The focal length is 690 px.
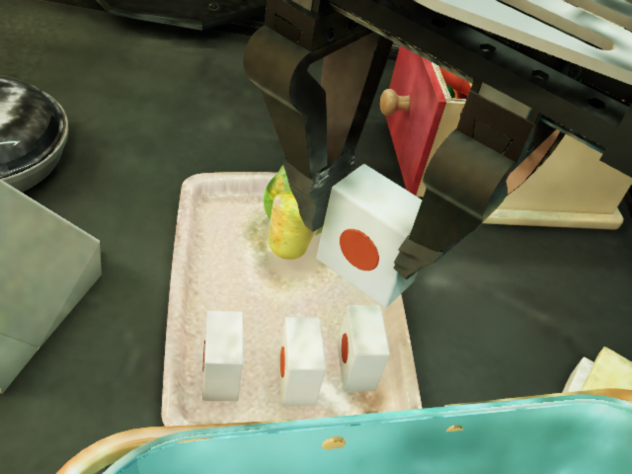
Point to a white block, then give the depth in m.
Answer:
(302, 375), 0.374 m

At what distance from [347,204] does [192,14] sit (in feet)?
1.481

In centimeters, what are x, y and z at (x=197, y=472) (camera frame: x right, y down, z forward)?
(-4.3, 8.5, 24.9)

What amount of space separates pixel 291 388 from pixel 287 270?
10.6cm

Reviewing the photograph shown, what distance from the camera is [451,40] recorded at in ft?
0.570

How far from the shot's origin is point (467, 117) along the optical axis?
181 mm

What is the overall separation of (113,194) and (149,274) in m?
0.081

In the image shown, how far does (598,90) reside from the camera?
18.4 cm

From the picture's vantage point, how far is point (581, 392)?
0.918 feet

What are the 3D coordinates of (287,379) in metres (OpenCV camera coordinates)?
(-0.015, 0.078, 0.376)

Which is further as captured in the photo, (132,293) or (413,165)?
(413,165)

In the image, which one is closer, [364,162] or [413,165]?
[413,165]

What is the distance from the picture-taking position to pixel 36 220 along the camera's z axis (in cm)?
35.2

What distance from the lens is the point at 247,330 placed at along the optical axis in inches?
16.91

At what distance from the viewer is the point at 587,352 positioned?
1.514ft

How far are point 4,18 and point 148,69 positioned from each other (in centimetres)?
15.1

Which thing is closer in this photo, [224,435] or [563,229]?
[224,435]

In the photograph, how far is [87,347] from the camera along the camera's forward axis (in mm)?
409
